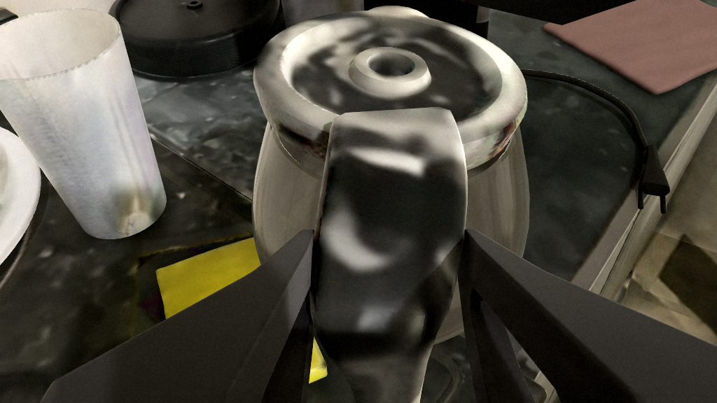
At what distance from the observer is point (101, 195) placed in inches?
15.11

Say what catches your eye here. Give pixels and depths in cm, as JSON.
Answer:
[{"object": "black power plug", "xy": [655, 171], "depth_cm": 42.6}, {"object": "white plastic cup", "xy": [103, 117], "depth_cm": 34.6}]

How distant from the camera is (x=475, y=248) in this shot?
4.49 inches

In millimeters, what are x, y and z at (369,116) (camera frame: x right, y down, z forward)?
(3, -22, 146)

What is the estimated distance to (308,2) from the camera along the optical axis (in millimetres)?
357

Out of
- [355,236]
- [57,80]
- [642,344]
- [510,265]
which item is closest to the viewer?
[642,344]

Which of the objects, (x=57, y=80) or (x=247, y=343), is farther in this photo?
(x=57, y=80)

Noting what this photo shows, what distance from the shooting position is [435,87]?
0.182 m

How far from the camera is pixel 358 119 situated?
145 millimetres

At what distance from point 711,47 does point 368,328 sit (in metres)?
0.603

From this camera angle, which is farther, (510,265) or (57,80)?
(57,80)

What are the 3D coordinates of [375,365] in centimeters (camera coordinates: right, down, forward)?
(0.4, 3.5, 11.7)

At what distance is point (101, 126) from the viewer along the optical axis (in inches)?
13.74

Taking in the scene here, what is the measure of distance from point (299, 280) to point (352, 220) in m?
0.024

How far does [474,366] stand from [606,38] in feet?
1.820

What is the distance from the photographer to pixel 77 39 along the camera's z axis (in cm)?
38.3

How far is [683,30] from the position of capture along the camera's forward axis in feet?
1.913

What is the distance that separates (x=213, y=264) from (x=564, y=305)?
325mm
